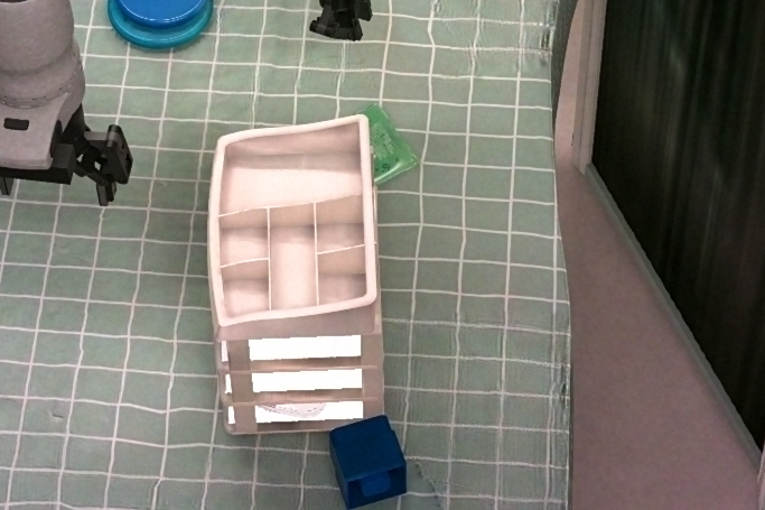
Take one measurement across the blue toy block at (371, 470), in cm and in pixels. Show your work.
Physical size: about 8.5 cm
Opposite edges: (356, 421), (380, 500)
Size in pixels = sqrt((380 - 356)^2 + (500 - 421)^2) = 83 px
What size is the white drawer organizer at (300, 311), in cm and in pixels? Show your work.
Physical size: about 31.2 cm
Opposite edges: (286, 126), (301, 431)
Size in pixels = sqrt((301 - 286)^2 + (431 - 126)^2) = 305 px
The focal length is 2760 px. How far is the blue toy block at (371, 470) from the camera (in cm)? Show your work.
Depth = focal length * physical size / size in pixels = 2760 * 8.5 / 83 = 282.7 cm
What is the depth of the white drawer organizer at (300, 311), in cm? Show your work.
Depth = focal length * physical size / size in pixels = 2760 * 31.2 / 305 = 282.3 cm
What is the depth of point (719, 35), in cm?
314.2
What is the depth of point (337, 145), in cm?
270.9
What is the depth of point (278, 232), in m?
2.665
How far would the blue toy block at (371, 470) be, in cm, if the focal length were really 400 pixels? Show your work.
Depth = focal length * physical size / size in pixels = 400 * 8.5 / 83 = 41.0 cm
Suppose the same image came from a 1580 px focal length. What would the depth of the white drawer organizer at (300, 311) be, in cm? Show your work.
Depth = focal length * physical size / size in pixels = 1580 * 31.2 / 305 = 161.6 cm
